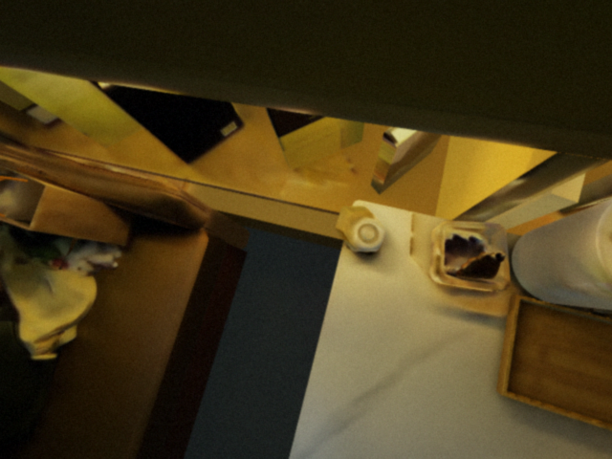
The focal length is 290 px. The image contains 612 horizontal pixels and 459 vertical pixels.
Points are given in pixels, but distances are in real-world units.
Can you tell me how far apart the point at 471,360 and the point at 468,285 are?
11.3cm

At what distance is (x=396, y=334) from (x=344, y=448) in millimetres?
184

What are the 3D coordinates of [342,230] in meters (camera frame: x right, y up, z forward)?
(0.059, -0.001, 0.474)

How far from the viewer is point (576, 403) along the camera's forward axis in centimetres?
40.8

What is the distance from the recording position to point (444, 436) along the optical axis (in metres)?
0.42

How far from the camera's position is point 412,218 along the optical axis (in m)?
0.49

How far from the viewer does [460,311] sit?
453mm

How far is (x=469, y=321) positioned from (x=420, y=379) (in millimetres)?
114

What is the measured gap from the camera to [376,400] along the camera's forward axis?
0.44 m

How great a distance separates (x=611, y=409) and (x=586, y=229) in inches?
10.89

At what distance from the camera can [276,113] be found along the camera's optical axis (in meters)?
0.46

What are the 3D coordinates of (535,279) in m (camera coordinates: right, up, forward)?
(0.312, -0.068, 0.409)

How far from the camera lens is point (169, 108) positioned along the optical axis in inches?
21.19

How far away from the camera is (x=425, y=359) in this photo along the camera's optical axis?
444 mm
